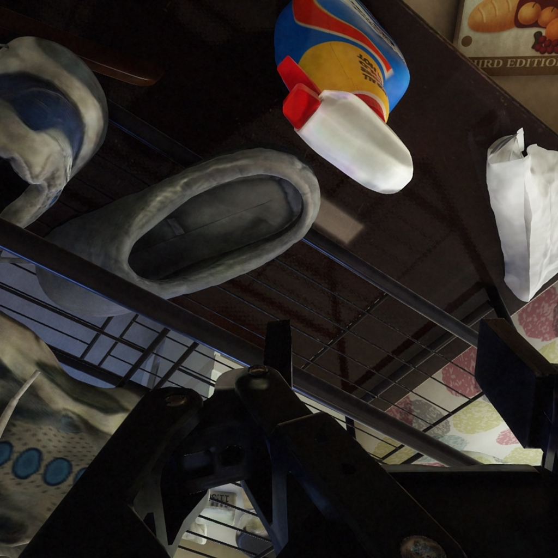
Give the range difference of the grey slipper located at (x=196, y=238) relative to the black metal shoe rack located at (x=433, y=446). Report lengths in mm. Use a full sentence.
Relative to the black metal shoe rack located at (x=433, y=446), the grey slipper located at (x=196, y=238) is further back by 73 millimeters.
Can you tell me which is farther away, the spot at pixel (x=139, y=302) or the spot at pixel (x=398, y=103)? Use a full sentence.
In this photo, of the spot at pixel (x=139, y=302) and the spot at pixel (x=398, y=103), the more distant one is the spot at pixel (x=398, y=103).
Length of the straight line joining the black metal shoe rack located at (x=433, y=446) and the spot at pixel (x=398, y=103)? Report lengths in mm. Use a full sentence.
The distance of the black metal shoe rack located at (x=433, y=446) from the spot at pixel (x=398, y=103) is about 339 millimeters.
Where along the depth axis is the spot at pixel (x=168, y=168), counting from the camera? Report lengths in mm. Use a full sentence.
Seen from the camera, the spot at pixel (x=168, y=168) lies at a depth of 579 millimeters.
How far away from the viewer does the spot at pixel (x=501, y=47) sit? Report lengths in mm. Use a full sentence.
The z-distance from the camera to the spot at pixel (x=501, y=47) is 586 millimeters.
distance from the grey slipper located at (x=196, y=238) to the spot at pixel (x=168, y=168)? Report lengths in mm. Use a full sentence.
A straight line from the grey slipper located at (x=196, y=238) to the spot at pixel (x=168, y=168) would be 178 millimeters long.
depth of the spot at pixel (x=204, y=31)
Report lengths in mm. Use a full sentence.
The camera's distance to the spot at pixel (x=204, y=31) comes out to 491 millimeters.
Estimate the distance between the camera and the spot at pixel (x=381, y=367). Report lengths in mm. Use a full sentence.
The depth of the spot at pixel (x=381, y=367) is 777 millimeters.
